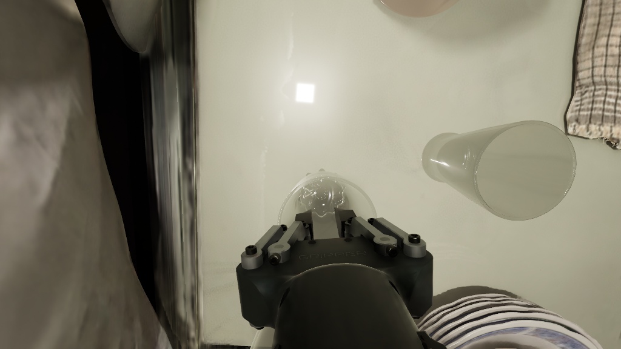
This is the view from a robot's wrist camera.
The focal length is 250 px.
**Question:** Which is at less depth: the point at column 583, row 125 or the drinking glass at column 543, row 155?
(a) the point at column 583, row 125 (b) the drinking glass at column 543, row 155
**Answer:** (b)

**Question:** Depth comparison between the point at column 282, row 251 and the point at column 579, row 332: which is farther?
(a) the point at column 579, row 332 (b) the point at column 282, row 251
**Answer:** (a)

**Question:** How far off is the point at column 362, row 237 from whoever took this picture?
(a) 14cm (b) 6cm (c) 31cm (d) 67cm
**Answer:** (a)

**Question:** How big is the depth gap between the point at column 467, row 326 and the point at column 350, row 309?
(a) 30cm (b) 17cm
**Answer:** (b)

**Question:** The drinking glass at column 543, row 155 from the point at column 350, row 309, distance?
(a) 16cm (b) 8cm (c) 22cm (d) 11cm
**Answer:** (c)

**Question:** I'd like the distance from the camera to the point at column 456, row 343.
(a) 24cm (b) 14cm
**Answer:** (a)

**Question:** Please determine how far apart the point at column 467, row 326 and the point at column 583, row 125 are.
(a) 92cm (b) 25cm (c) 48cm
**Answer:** (b)

